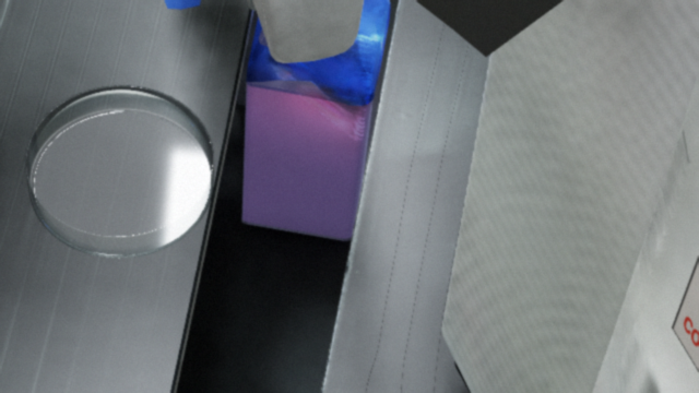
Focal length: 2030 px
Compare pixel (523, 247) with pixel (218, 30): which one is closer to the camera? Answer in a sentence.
Pixel (523, 247) is nearer the lens.
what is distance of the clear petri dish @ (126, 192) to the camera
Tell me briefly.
Looks like 98.0 cm.
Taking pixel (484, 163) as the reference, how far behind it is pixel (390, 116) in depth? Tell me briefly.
Something like 24.2 cm.
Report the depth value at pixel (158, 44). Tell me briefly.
103.6 cm from the camera.
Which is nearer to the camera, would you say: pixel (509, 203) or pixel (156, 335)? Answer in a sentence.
Pixel (509, 203) is closest.
